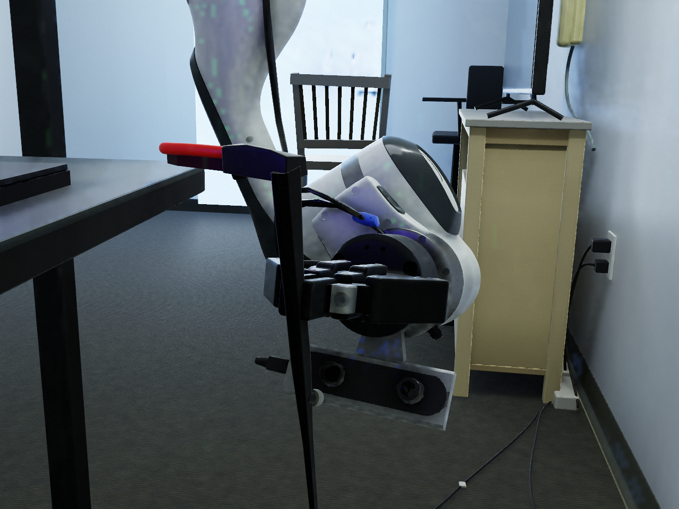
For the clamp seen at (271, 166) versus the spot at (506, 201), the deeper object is the spot at (506, 201).
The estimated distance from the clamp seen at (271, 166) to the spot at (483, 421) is 5.2 feet.
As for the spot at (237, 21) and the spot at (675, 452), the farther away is the spot at (675, 452).
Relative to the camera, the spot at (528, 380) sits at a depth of 6.8 feet.
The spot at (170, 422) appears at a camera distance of 5.8 feet.
